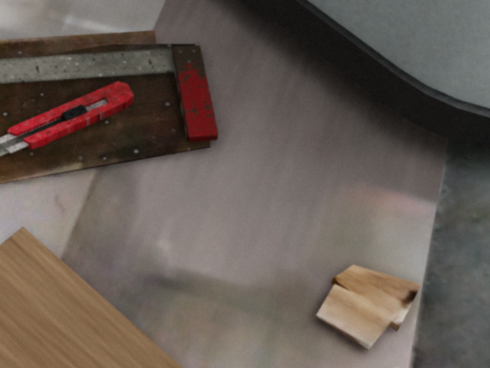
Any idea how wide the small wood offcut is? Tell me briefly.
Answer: roughly 6.4 centimetres
